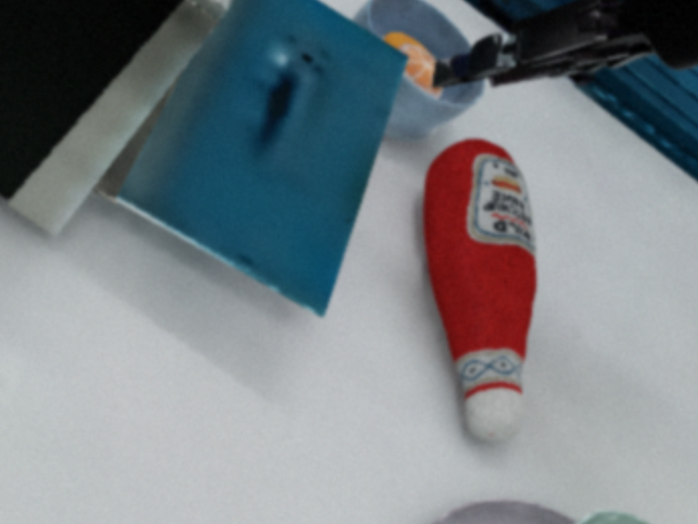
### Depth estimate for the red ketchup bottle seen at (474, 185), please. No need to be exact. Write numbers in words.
one hundred ten centimetres

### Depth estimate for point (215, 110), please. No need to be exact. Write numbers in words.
ninety-nine centimetres

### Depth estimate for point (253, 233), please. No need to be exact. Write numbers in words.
ninety-four centimetres

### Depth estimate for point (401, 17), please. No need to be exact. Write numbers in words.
one hundred twenty-two centimetres

